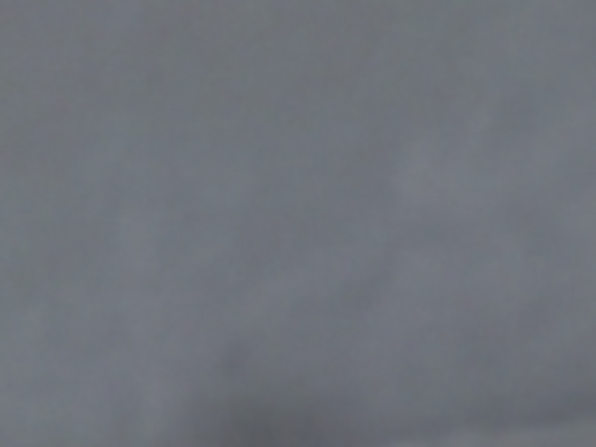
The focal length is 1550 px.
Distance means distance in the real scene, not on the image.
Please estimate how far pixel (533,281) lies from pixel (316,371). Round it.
4 centimetres
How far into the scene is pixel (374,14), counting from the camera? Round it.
30 centimetres
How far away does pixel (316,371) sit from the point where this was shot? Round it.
29 centimetres
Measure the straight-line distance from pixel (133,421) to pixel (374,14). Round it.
9 centimetres
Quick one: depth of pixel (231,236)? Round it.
30 centimetres
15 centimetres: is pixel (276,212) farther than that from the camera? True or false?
true
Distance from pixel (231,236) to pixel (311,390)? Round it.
3 centimetres
